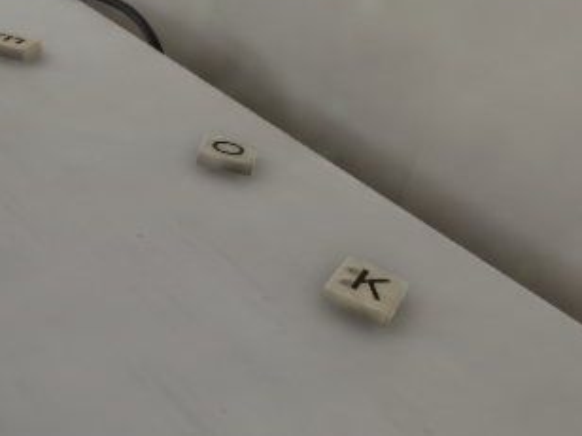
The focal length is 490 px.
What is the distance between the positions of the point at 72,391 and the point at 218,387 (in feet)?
0.086

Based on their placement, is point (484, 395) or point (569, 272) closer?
point (484, 395)

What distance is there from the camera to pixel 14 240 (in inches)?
4.99

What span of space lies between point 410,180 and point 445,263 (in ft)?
0.343

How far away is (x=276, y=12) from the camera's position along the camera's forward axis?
315 mm

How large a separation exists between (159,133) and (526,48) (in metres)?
0.151

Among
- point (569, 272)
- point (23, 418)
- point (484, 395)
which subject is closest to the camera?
point (23, 418)

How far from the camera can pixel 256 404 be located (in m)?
0.096

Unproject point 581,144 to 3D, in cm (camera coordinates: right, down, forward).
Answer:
(11.8, -2.9, 19.1)

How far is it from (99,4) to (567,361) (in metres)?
0.492

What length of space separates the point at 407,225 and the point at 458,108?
0.084m

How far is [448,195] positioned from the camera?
24.2 centimetres

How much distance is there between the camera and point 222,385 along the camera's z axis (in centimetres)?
9.9

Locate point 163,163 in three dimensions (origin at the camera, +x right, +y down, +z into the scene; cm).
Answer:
(-4.2, -1.7, 17.8)

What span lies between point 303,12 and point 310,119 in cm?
5.8

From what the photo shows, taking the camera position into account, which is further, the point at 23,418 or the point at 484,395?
the point at 484,395

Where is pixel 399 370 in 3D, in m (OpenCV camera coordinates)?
(0.026, 0.037, 0.112)

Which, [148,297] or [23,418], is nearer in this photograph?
[23,418]

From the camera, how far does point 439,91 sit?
238 millimetres

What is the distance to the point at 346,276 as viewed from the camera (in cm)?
13.3

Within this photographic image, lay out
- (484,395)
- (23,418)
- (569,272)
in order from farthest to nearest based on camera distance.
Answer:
1. (569,272)
2. (484,395)
3. (23,418)

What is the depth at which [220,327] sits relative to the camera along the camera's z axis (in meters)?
0.114

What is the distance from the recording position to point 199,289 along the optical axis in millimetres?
124
